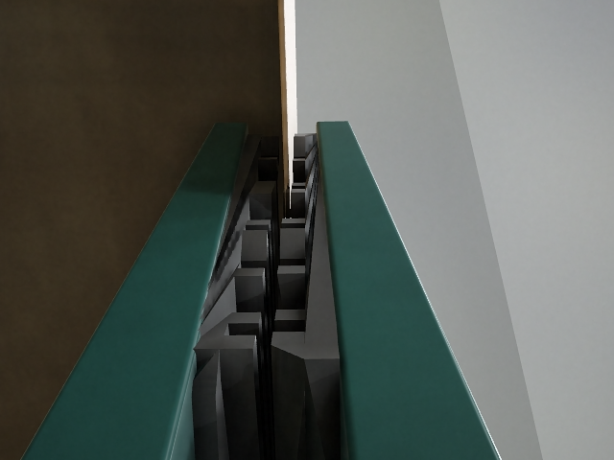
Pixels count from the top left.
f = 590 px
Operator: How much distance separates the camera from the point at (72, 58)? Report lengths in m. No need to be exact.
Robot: That's 0.08 m.
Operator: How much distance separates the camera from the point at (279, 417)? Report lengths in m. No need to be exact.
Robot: That's 0.04 m.
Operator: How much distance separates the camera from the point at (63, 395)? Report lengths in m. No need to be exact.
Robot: That's 0.03 m.
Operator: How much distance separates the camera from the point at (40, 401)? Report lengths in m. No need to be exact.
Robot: That's 0.12 m.
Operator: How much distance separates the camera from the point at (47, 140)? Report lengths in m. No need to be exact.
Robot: That's 0.09 m.
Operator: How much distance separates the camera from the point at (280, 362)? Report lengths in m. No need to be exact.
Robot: That's 0.04 m.
